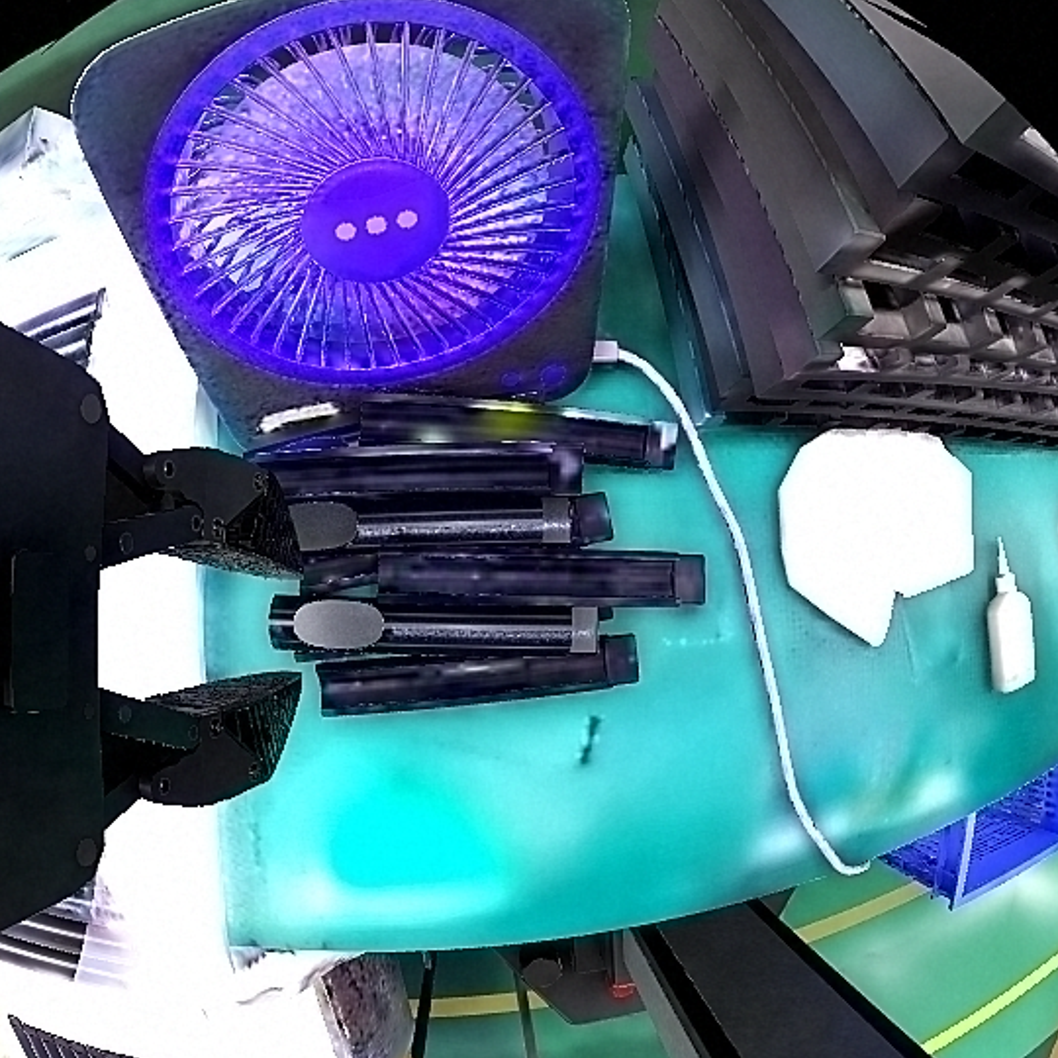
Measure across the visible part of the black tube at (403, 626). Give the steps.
Physical size ≈ 13.0 cm
Edge pixels: (268, 621), (599, 634)
Size in pixels = √((599 − 268)² + (634 − 621)²) = 331 px
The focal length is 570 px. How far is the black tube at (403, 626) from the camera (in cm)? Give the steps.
Distance from the camera = focal length × physical size / size in pixels = 570 × 13.0 / 331 = 22.4 cm
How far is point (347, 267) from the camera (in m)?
0.15
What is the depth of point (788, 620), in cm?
23.7
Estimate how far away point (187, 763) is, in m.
0.11
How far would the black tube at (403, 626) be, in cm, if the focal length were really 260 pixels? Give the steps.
Distance from the camera = focal length × physical size / size in pixels = 260 × 13.0 / 331 = 10.2 cm
